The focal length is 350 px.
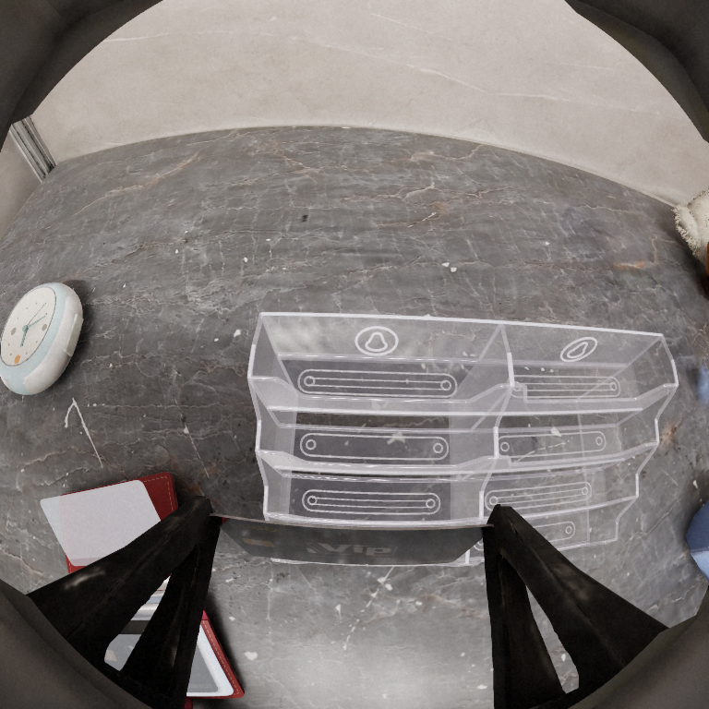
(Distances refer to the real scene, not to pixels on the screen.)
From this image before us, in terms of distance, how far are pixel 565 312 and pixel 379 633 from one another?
0.883 ft

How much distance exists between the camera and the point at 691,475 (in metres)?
0.188

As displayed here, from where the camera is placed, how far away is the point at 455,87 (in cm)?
32.5

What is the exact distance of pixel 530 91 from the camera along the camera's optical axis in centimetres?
30.5

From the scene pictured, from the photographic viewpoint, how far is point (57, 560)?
16.8 cm

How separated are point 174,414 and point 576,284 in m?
0.339

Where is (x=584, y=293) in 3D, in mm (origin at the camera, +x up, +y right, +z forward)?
(54, 202, 262)

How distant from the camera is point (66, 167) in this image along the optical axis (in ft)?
1.275

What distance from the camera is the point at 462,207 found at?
11.91 inches

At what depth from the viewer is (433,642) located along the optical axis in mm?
158

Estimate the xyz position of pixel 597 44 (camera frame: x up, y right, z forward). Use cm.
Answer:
(34.9, 27.4, 21.9)

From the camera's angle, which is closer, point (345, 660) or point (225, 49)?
point (345, 660)

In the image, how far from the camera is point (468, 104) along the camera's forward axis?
34.3cm

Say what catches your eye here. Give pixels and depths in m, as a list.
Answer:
- clear acrylic rack (583, 371): 0.158 m

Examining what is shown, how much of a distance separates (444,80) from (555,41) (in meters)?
0.146

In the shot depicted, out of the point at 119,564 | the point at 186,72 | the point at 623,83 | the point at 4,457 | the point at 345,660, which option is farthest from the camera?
the point at 186,72

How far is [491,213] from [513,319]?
0.389ft

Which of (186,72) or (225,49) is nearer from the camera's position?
(225,49)
